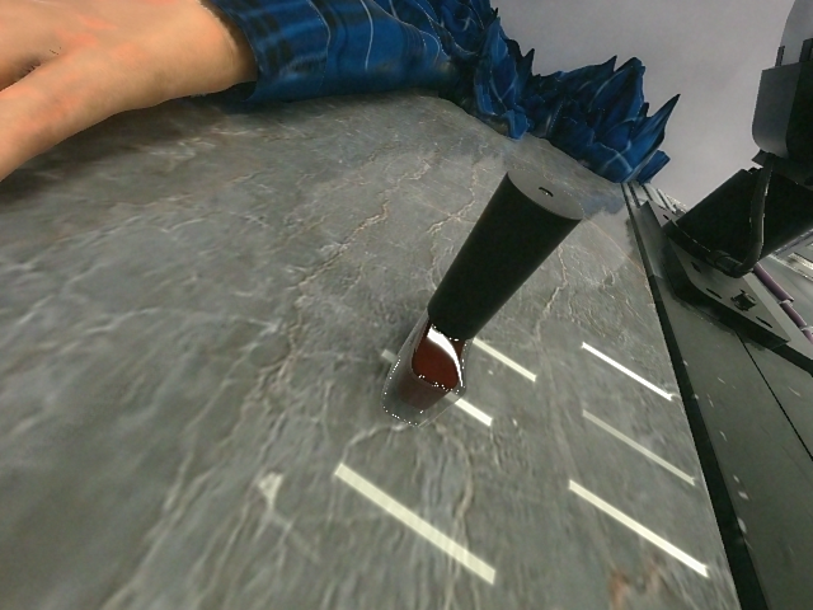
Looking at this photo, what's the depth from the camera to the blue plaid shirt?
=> Roughly 0.375 m.
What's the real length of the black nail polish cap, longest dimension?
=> I'd put the black nail polish cap at 0.037 m.
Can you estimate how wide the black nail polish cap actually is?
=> 0.014 m, roughly.
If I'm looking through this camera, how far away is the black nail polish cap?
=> 0.049 m, roughly.
